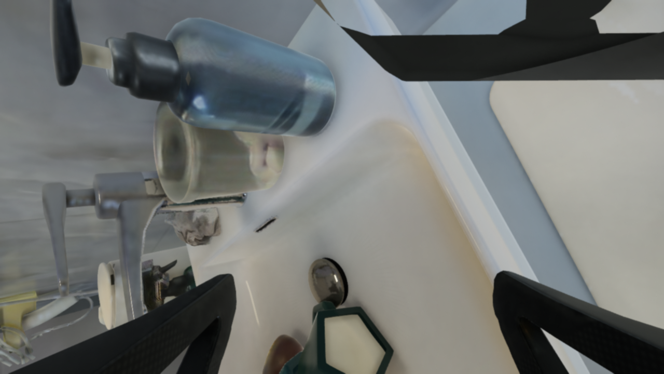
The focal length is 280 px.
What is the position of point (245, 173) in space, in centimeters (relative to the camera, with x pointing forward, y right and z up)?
(25.4, -7.9, 1.2)

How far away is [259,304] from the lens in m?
0.505

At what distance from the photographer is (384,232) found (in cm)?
31.1

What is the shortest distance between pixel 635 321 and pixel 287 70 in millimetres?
194

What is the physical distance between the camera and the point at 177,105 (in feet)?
0.555

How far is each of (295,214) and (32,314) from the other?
30.51 inches

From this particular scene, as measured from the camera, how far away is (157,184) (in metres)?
0.278

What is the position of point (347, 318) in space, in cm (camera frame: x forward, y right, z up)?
(32.8, 1.8, -15.3)

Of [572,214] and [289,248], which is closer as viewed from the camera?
[572,214]

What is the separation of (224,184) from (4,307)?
0.798 meters

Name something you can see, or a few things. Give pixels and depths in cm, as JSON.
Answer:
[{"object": "blue soap dispenser", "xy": [247, 77], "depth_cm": 17.0}, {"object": "tap lever", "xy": [51, 201], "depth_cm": 22.7}, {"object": "chrome drain stopper", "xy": [321, 278], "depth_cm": 37.0}]

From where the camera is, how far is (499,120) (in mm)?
250

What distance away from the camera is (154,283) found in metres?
0.509

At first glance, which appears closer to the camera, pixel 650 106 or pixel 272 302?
pixel 650 106

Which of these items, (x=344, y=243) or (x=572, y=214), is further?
(x=344, y=243)

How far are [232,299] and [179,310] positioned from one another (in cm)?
3.1

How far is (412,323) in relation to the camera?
0.967 ft

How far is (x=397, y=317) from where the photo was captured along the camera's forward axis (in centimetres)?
30.8
